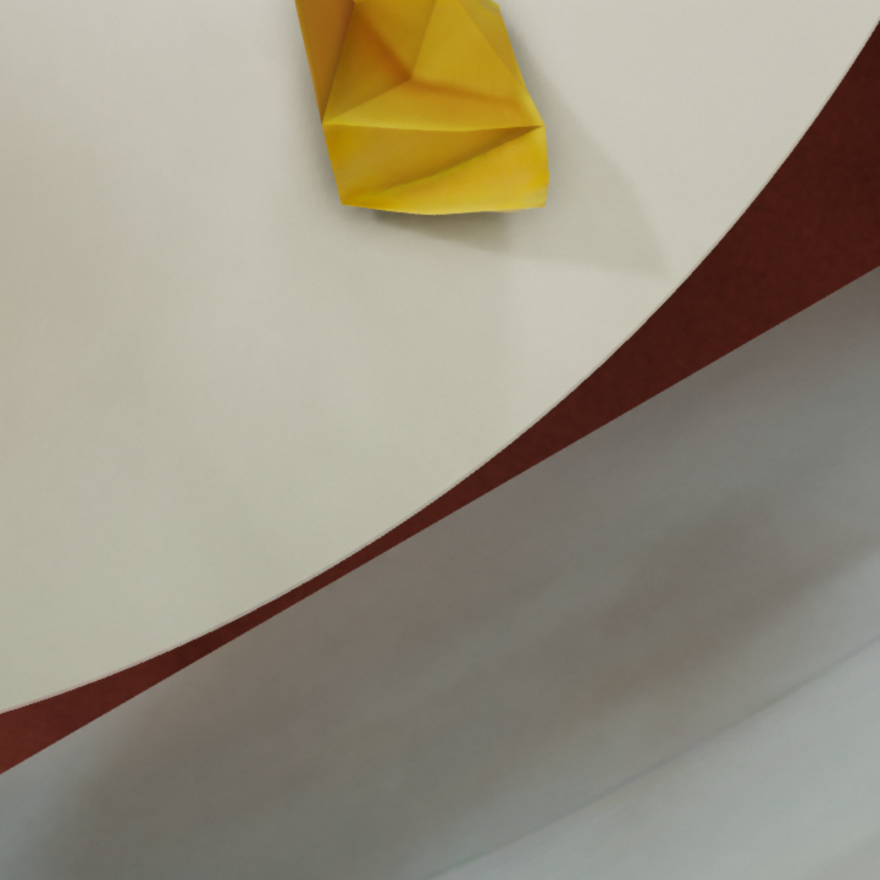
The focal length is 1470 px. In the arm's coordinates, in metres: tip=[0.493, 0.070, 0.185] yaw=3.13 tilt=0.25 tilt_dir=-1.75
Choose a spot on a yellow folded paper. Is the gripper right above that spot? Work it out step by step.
Yellow folded paper: at (415, 98)
Where the gripper would land: (238, 330)
Offset right in the picture ≈ 0.044 m
Offset up in the picture ≈ 0.057 m
Picture right, in the arm's axes = (cos(yaw), sin(yaw)) = (cos(3.13), sin(3.13)) = (-1.000, 0.012)
Picture up, in the arm's axes = (-sin(yaw), cos(yaw)) = (-0.012, -1.000)
Move = offset right × picture right + offset up × picture up = 0.044 × (-1.000, 0.012) + 0.057 × (-0.012, -1.000) = (-0.045, -0.056) m
New position = tip + move = (0.493, 0.070) + (-0.045, -0.056) = (0.448, 0.014) m
Length of the move = √((-0.045)² + (-0.056)²) = 0.072 m
Lined up (within 0.02 m)? 0.072 ≥ 0.02, so no
